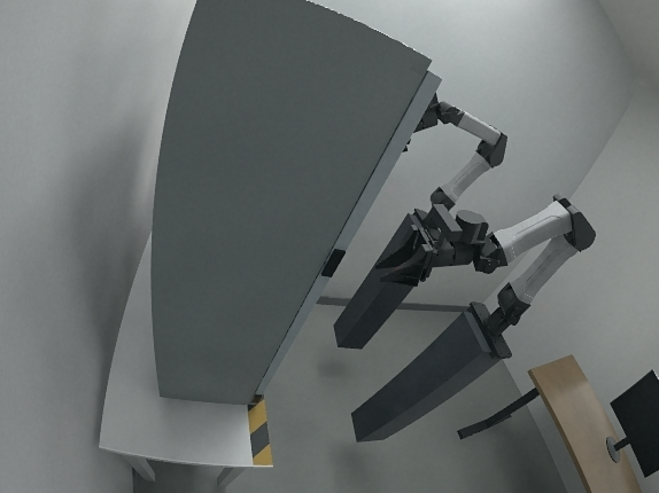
> What's the camera's distance to the point at (218, 275) in meters? Tell me briefly.
Depth: 0.401 meters.
> What depth would a depth sensor at the camera report for the point at (641, 396) in meters? Tell me briefly.
The depth is 0.976 meters.
> Tell me the distance from the camera to the point at (242, 231). (in meters) Tell me briefly.
0.362 meters.
> Tell me which of the point at (307, 377) and the point at (206, 447) is more distant from the lens. Tell me briefly.
Probably the point at (307, 377).
> Guess how far the point at (412, 25) is from the lens. (in meters) Tell me briefly.
It's 1.075 meters away.
> Say the depth of the point at (325, 268). (in meters) Tell me briefly.
0.422 meters.
